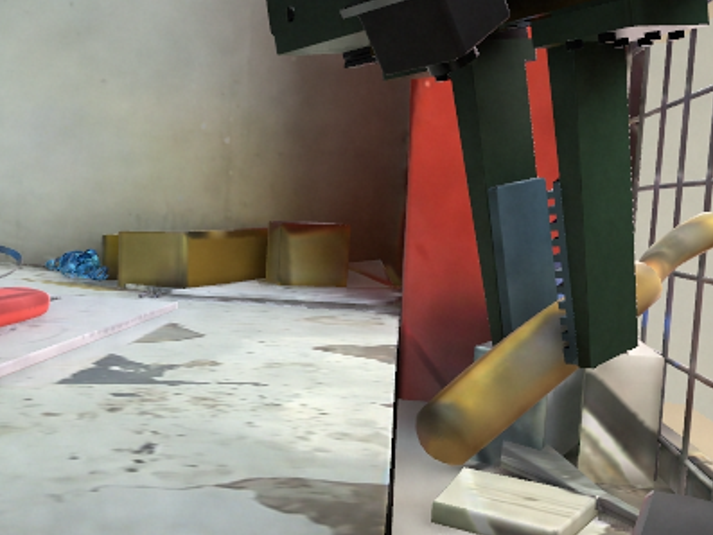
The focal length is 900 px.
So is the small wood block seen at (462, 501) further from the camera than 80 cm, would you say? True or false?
false

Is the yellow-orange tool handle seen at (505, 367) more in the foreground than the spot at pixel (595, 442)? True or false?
true

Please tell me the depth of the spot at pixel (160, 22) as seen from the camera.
approx. 107.4 cm

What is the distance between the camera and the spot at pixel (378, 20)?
approx. 20.2 cm

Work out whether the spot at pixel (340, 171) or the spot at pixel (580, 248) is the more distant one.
the spot at pixel (340, 171)

